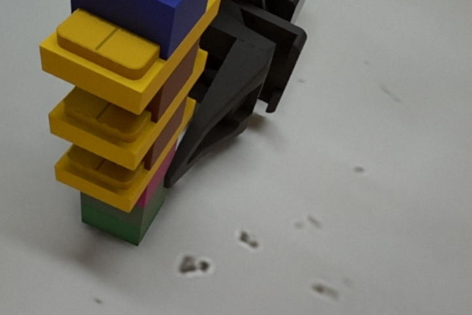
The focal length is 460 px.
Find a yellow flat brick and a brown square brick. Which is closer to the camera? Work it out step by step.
Yellow flat brick: pixel (124, 81), depth ≈ 13.1 cm
Brown square brick: pixel (166, 134), depth ≈ 18.6 cm
Depths: 13.1 < 18.6
Answer: yellow flat brick
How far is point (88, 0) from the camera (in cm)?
13.3
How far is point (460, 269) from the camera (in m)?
0.293
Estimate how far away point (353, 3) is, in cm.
44.0
